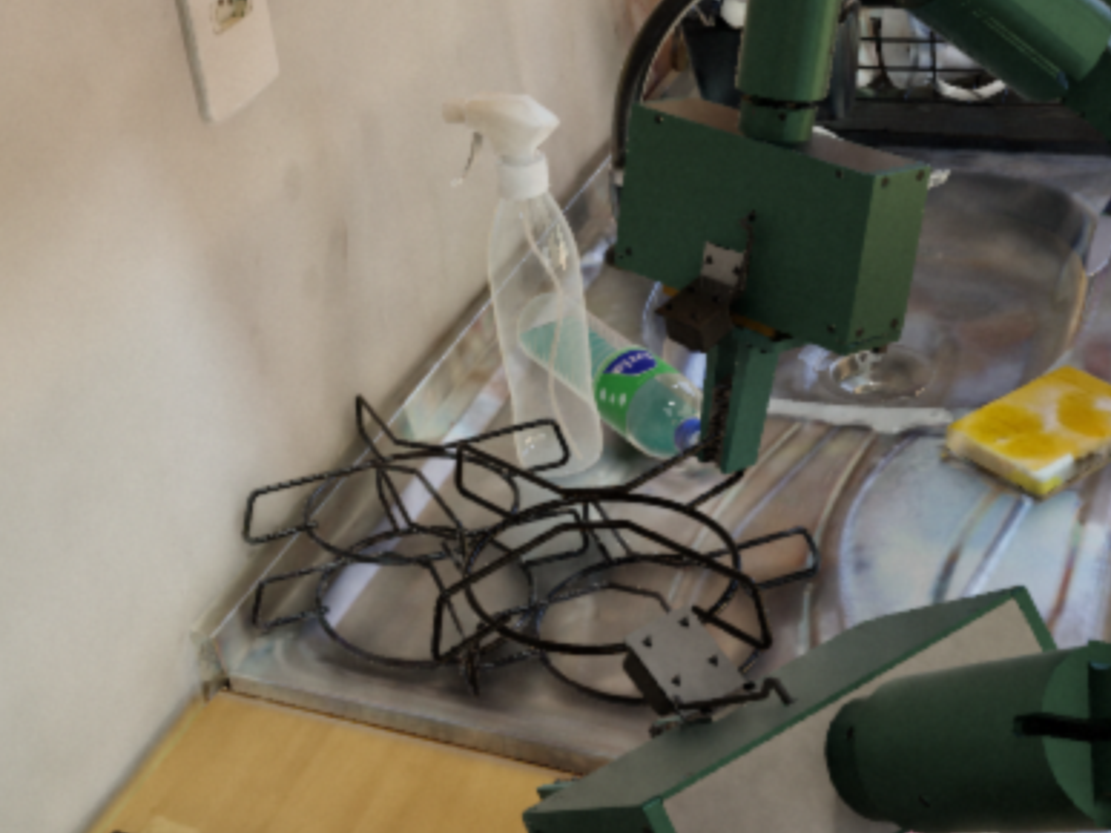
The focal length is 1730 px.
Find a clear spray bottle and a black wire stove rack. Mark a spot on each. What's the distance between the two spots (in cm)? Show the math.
Clear spray bottle: at (523, 300), depth ≈ 110.7 cm
Black wire stove rack: at (500, 627), depth ≈ 82.2 cm
Offset across the image ≈ 16.0 cm
Depth offset = 110.7 − 82.2 = 28.5 cm
Distance = √(offset across the image² + depth offset²) = √(16.0² + 28.5²) = 32.7 cm
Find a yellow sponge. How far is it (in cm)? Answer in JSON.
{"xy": [1055, 432], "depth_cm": 108.9}
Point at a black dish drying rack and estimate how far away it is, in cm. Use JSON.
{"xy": [842, 84], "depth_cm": 149.9}
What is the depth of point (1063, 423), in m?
1.096
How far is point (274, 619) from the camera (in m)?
1.066
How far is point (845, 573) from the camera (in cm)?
103.1
